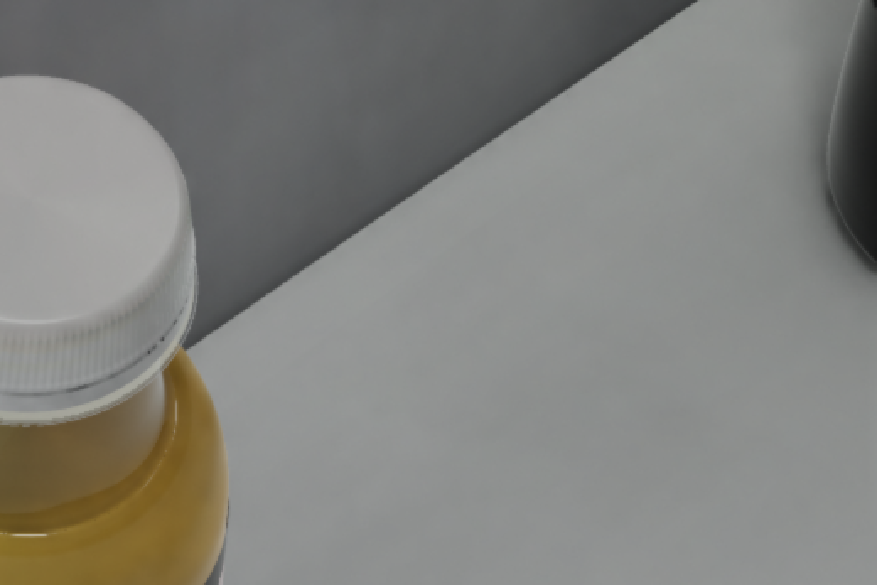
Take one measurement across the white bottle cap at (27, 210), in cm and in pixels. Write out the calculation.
True size ≈ 4.0 cm
Edge pixels: (27, 75), (27, 412)
Apparent size = 412 − 75 = 337 px
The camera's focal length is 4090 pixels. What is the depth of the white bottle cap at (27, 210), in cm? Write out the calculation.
Distance from the camera = focal length × true size / apparent size = 4090 × 4.0 / 337 = 48.5 cm
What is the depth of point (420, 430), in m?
0.682
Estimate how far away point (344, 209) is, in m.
0.697
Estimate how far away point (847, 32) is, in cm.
73.9
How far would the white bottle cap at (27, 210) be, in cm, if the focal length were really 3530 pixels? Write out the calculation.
Distance from the camera = focal length × true size / apparent size = 3530 × 4.0 / 337 = 41.9 cm
